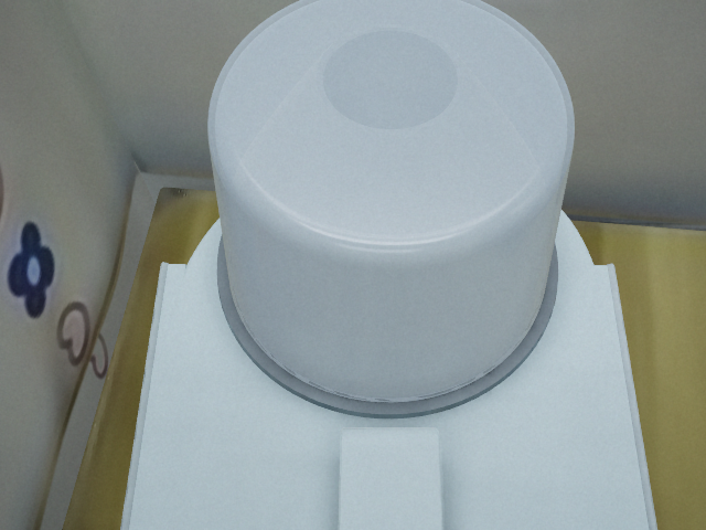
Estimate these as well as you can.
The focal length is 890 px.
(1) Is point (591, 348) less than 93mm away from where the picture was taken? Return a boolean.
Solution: False
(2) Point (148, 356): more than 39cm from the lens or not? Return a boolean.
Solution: False
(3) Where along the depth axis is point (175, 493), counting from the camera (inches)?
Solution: 7.6in
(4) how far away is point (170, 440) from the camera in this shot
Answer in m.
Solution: 0.201m
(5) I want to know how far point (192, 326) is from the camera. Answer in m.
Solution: 0.216m
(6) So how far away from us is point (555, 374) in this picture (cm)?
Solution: 20.7cm
